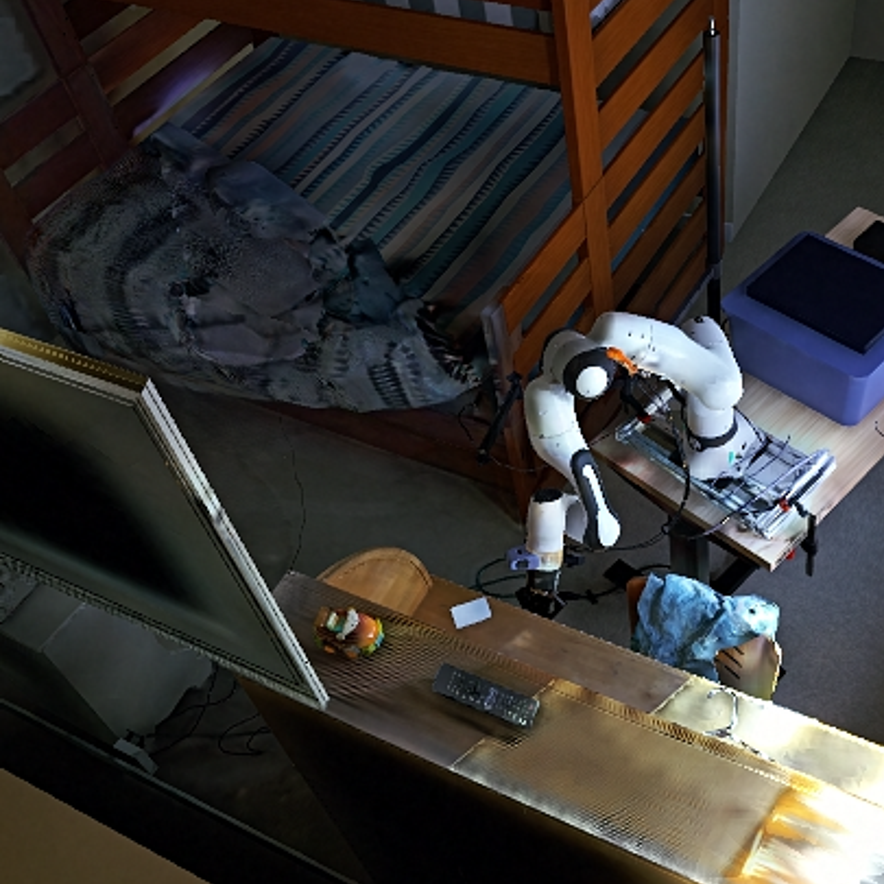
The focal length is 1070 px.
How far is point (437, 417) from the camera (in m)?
3.41
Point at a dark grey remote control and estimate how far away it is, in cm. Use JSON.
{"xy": [466, 695], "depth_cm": 186.2}
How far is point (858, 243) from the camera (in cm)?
310.4
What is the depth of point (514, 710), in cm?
184.3
